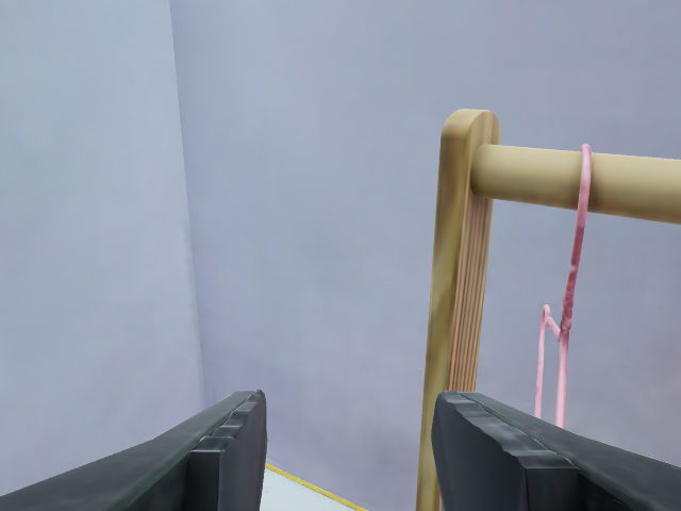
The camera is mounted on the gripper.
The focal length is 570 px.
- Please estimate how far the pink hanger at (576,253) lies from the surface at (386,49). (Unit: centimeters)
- Just about 40.3 cm.
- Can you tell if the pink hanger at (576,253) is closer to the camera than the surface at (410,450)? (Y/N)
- Y
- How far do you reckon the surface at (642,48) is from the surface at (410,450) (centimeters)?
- The distance is about 52.0 cm.
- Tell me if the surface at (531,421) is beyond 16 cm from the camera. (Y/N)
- N
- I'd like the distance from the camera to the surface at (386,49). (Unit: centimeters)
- Approximately 62.0 cm.
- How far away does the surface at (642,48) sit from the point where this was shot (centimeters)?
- About 50.2 cm from the camera.
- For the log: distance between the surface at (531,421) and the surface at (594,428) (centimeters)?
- roughly 60.8 cm
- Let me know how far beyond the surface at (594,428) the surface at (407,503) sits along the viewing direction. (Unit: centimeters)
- Depth difference is 15.1 cm.
